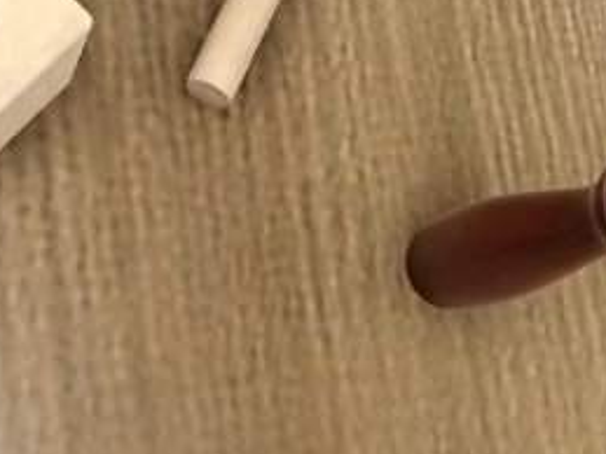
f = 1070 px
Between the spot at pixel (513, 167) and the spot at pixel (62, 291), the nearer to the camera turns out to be the spot at pixel (62, 291).
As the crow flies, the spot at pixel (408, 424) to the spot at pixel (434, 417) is 0.5 centimeters.
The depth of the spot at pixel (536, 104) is 22.1 centimeters.
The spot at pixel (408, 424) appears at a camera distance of 19.8 centimeters.
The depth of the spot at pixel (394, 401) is 19.7 centimeters.
